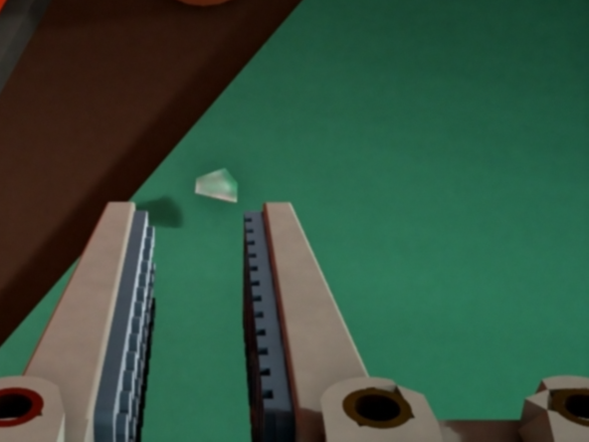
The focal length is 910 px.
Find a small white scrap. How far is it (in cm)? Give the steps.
Location: (215, 188)
Edge pixels: (196, 183), (236, 186)
Apparent size = sqrt((236 - 196)^2 + (186 - 183)^2) = 40 px
Actual size: about 1.0 cm
Distance = focal length * actual size / apparent size = 910 * 1.0 / 40 = 22.8 cm
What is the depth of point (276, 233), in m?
0.129
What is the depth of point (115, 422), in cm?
9.1
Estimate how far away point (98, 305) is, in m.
0.109
